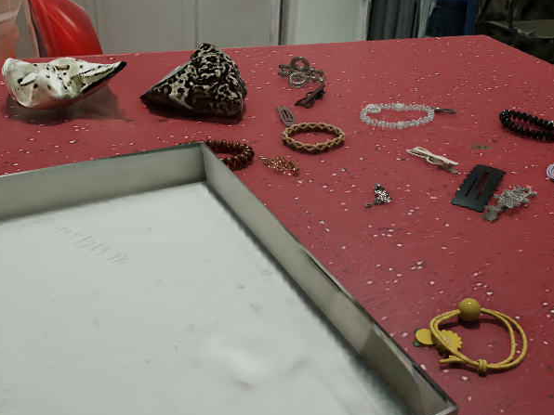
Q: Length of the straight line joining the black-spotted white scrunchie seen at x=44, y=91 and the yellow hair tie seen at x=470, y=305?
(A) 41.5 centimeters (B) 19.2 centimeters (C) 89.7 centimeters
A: (A)
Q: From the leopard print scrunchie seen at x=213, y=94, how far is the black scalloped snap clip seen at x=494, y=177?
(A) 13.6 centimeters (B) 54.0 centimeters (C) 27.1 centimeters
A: (C)
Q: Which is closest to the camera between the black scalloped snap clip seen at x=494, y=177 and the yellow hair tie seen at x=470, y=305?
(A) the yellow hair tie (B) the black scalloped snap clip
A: (A)
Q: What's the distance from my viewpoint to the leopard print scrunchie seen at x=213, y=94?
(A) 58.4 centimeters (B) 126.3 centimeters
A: (A)
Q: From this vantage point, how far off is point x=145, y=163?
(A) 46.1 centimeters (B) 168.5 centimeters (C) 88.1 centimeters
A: (A)
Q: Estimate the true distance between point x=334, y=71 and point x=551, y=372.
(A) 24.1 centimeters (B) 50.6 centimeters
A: (B)
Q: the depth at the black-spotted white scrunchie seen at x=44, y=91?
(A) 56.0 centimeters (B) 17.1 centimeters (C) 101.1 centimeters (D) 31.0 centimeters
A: (A)
